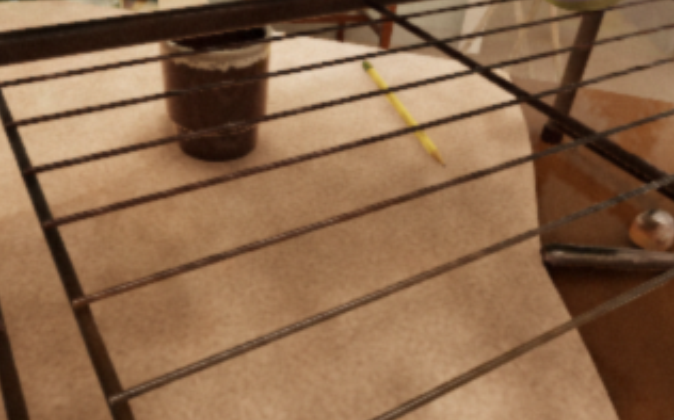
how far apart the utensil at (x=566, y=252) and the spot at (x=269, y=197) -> 0.186 m
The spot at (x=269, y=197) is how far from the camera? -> 0.421 m
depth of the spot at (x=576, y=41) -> 0.468 m
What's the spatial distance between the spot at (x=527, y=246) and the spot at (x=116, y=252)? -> 0.245 m
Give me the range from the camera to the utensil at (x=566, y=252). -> 0.388 m
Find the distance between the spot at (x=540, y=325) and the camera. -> 0.346 m
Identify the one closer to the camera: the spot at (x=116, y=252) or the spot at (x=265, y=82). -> The spot at (x=116, y=252)
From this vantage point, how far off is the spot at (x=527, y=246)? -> 0.399 m
